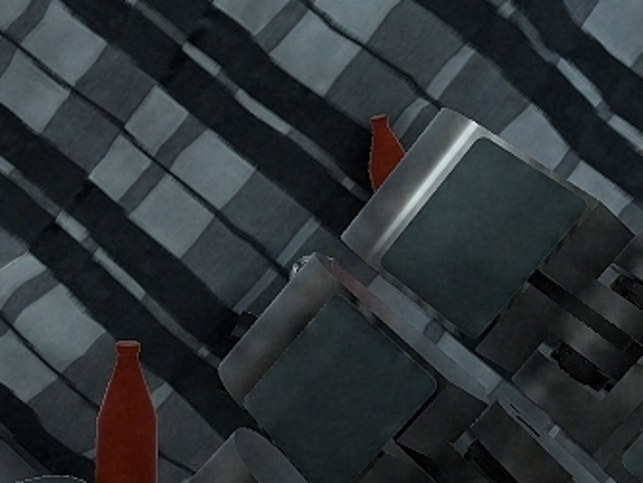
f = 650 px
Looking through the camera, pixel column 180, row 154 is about 17.8 cm away.
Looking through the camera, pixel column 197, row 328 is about 17.5 cm away.
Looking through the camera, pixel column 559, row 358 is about 9.8 cm away.
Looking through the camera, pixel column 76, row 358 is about 17.1 cm away.
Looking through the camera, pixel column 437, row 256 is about 9.1 cm away.
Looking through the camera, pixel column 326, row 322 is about 9.7 cm away.
